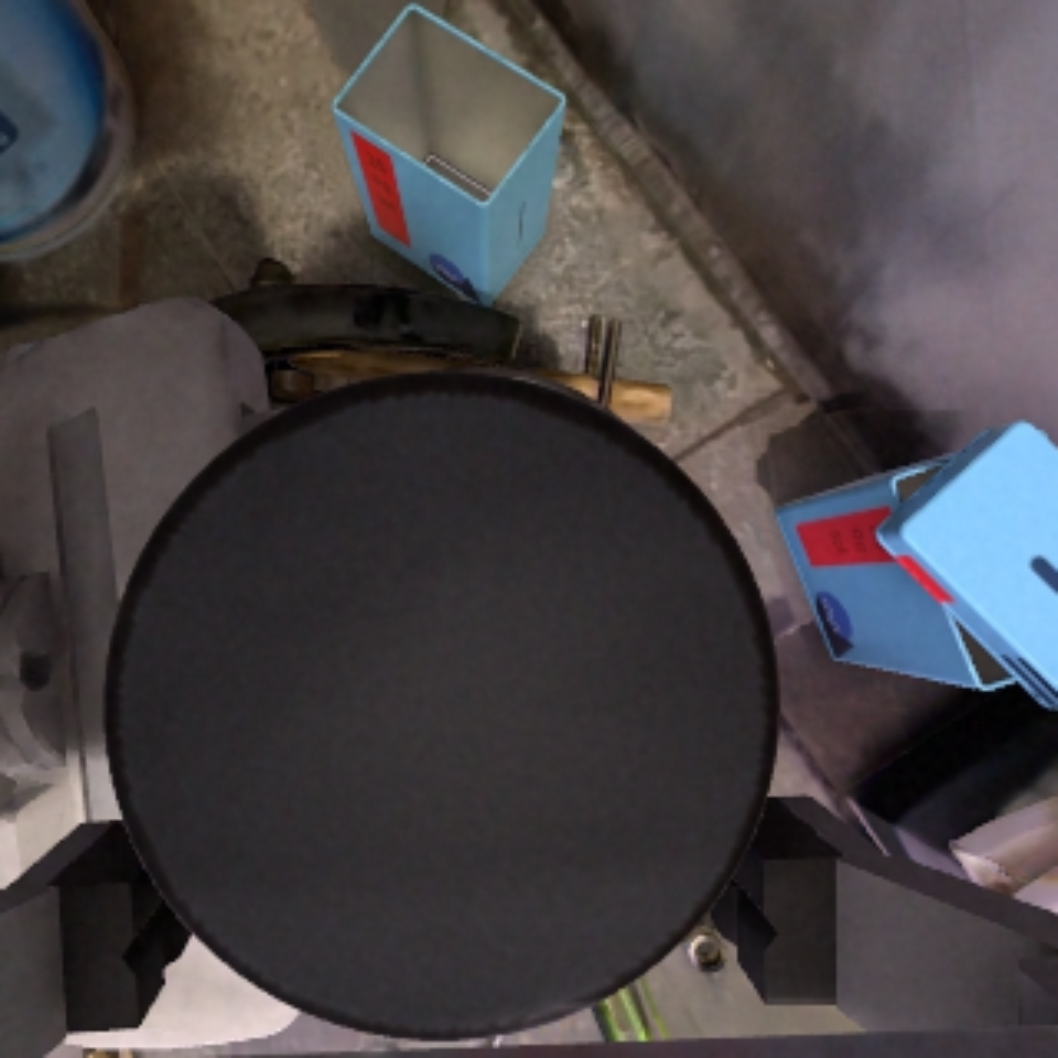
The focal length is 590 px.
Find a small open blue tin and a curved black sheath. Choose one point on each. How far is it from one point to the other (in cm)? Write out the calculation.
Small open blue tin: at (467, 140), depth: about 42.0 cm
Curved black sheath: at (305, 312), depth: about 41.3 cm
Gap in the image plane: about 16.9 cm
Depth gap = 42.0 - 41.3 = 0.7 cm
Total distance = sqrt(gap in the image plane^2 + depth gap^2) = sqrt(16.9^2 + 0.7^2) = 16.9 cm
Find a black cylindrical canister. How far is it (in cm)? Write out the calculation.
Pixel: (424, 682)
Edges: (102, 705), (780, 705)
Size in pixels = 780 - 102 = 678 px
Real size: about 7.8 cm
Depth = focal length * real size / size in pixels = 590 * 7.8 / 678 = 6.8 cm
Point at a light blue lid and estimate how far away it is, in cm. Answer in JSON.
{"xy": [1046, 537], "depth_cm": 27.4}
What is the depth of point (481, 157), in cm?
42.6
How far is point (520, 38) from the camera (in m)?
0.468
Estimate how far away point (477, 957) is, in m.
0.069
